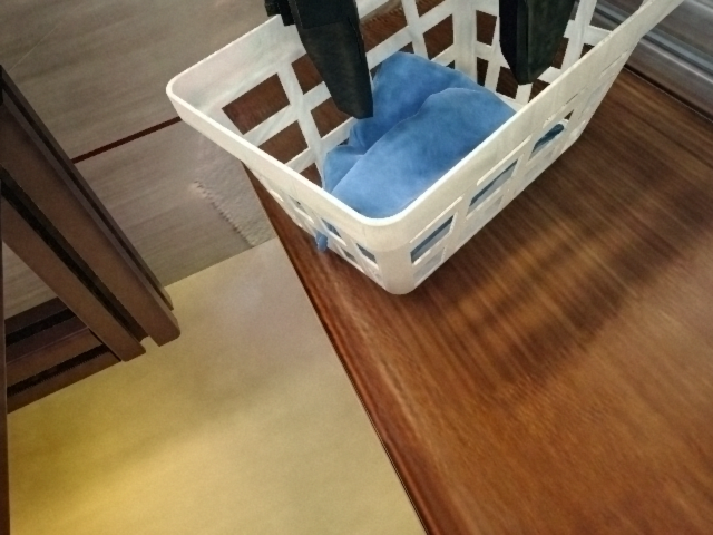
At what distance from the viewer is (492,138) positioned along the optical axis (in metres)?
0.13

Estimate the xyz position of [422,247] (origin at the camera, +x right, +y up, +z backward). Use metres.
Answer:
(0.024, 0.007, -0.196)

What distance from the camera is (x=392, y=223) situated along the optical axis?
0.12m

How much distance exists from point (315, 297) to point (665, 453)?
0.371 ft

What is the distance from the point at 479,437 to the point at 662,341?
0.06 m

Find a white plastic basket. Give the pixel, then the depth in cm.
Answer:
(206, 88), 18.4 cm

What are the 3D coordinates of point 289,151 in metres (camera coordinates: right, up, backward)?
(-0.030, 0.052, -0.245)

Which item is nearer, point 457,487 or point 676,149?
point 457,487

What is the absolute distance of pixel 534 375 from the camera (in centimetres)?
16.2

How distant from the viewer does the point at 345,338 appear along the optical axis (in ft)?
0.59

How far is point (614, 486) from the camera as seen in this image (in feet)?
0.46

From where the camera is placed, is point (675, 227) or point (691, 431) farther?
point (675, 227)

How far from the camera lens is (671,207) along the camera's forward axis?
19.2cm

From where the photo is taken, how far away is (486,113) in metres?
0.22

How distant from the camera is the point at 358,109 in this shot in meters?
0.18

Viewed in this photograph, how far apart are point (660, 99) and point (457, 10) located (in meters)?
0.09

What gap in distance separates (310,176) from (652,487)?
16.2cm

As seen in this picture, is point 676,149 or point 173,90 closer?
point 173,90
